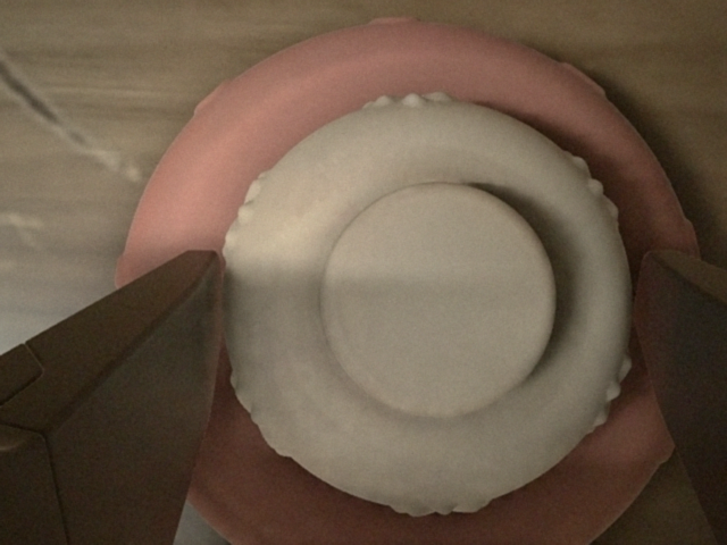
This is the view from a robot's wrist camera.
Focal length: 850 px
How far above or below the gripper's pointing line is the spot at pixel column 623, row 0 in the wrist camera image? up 3.0 cm
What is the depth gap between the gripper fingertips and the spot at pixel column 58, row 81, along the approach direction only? 3.6 cm
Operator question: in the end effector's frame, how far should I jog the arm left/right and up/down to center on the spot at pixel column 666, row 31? right 4.2 cm / up 2.5 cm
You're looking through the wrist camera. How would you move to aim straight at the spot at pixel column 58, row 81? left 5.7 cm / up 1.8 cm
